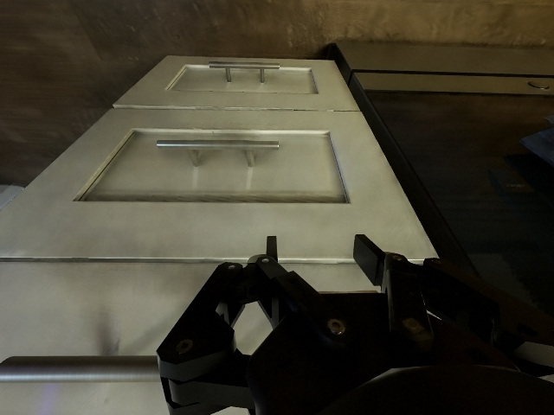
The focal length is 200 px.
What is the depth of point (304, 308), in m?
0.075
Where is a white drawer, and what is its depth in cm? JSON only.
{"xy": [292, 89], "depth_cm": 45.0}
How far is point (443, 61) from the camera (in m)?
0.506
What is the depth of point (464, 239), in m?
0.189
